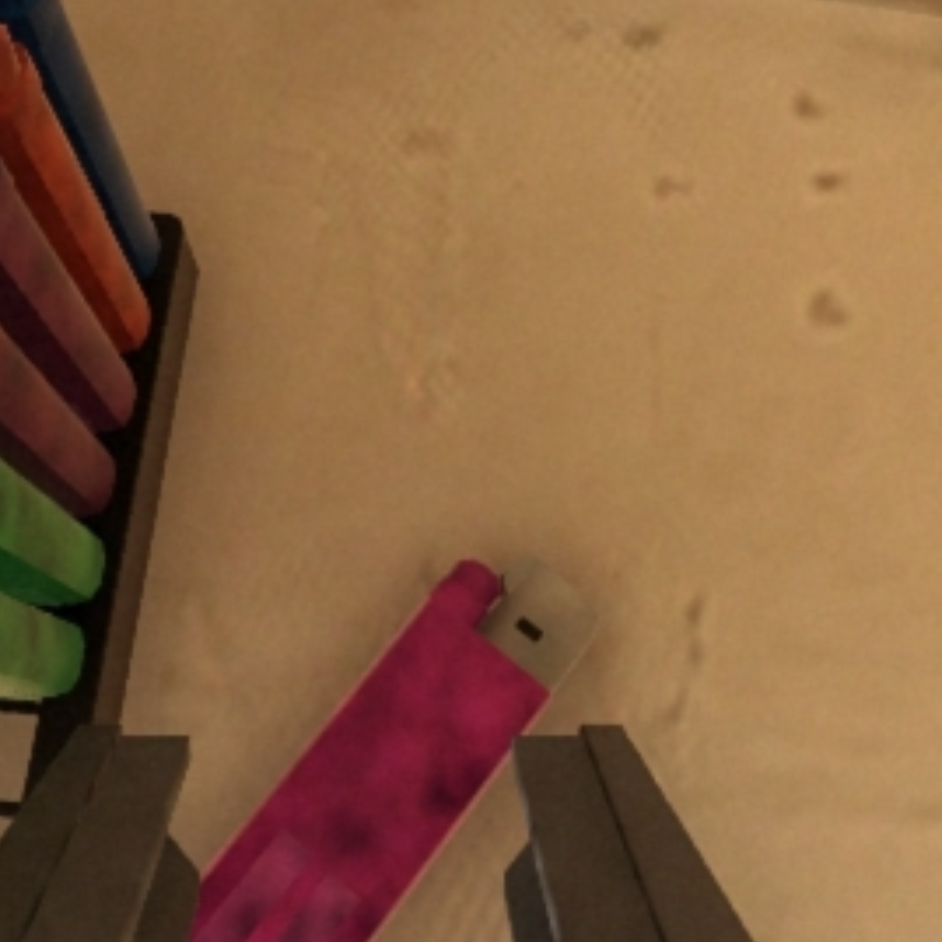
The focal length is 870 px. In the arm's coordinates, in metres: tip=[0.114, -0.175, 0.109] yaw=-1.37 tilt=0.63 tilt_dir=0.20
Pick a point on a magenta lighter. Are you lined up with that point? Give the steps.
Magenta lighter: pixel (372, 814)
Where the gripper would land if it went straight down: (356, 806)
Offset right in the image ~ 0.003 m
Offset up in the image ~ -0.001 m
Image right, in the arm's axes = (cos(yaw), sin(yaw)) = (cos(-1.37), sin(-1.37)) = (0.199, -0.980)
Image up, in the arm's axes = (-sin(yaw), cos(yaw)) = (0.980, 0.199)
Move = offset right * image right + offset up * image up = 0.003 * (0.199, -0.980) + (-0.001) * (0.980, 0.199) = (0.000, -0.003) m
Goal = tip + move = (0.114, -0.175) + (0.000, -0.003) = (0.114, -0.178) m
Distance to move = sqrt(0.000**2 + (-0.003)**2) = 0.003 m
Lined up (within 0.02 m)? 0.003 < 0.02, so yes
